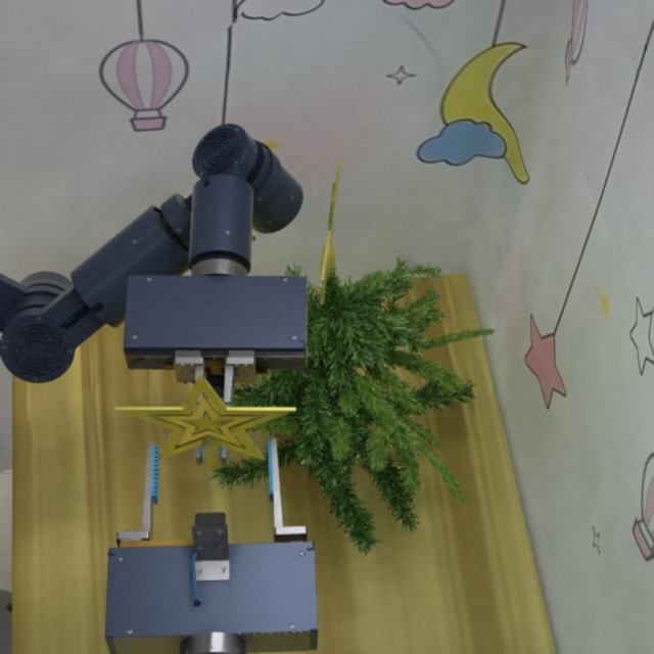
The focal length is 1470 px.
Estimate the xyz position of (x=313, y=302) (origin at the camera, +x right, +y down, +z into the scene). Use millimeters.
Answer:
(-14, -25, 1537)

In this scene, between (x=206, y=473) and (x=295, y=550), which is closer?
(x=295, y=550)

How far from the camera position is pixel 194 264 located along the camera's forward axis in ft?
4.408

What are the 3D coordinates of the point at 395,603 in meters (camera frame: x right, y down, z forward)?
(0.080, 0.319, 1.693)

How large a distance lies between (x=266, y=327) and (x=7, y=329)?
1.015 ft

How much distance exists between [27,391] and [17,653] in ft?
1.102

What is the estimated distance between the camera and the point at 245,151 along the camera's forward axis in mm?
1378

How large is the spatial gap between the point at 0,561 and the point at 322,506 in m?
0.929

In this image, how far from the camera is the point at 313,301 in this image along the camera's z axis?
1.538 metres

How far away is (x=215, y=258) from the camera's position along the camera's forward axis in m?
1.324

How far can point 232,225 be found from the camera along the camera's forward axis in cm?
133.4

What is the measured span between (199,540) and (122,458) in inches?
26.48

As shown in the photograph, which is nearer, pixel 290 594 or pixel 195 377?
pixel 290 594

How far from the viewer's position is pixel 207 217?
4.388 feet

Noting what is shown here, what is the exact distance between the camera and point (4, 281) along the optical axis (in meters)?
1.495

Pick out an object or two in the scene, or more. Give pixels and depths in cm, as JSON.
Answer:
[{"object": "gold star ornament", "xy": [207, 423], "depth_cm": 119.7}]

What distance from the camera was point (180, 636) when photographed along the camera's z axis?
1.101 meters

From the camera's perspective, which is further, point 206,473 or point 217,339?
point 206,473
